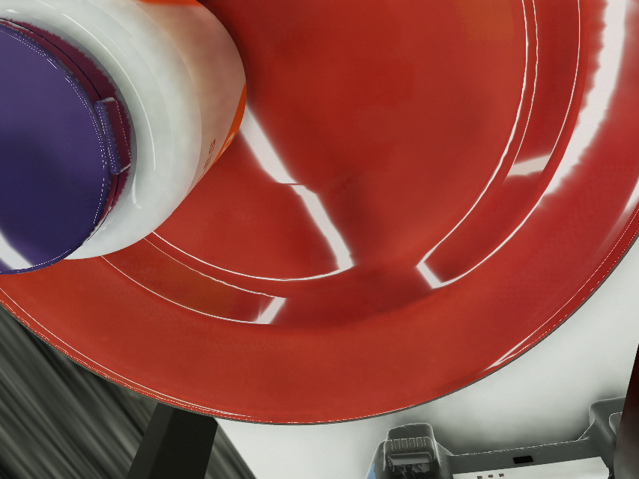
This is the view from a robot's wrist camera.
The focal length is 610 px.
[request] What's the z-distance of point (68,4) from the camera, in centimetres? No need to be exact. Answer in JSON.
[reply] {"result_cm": 12}
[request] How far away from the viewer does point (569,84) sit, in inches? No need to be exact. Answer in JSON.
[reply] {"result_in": 8}
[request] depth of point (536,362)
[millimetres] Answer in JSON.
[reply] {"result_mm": 249}
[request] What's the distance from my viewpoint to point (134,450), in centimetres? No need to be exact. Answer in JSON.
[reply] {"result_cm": 117}
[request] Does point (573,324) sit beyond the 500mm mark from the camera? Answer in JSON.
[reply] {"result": false}
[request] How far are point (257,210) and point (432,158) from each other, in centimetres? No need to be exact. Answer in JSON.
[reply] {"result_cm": 7}
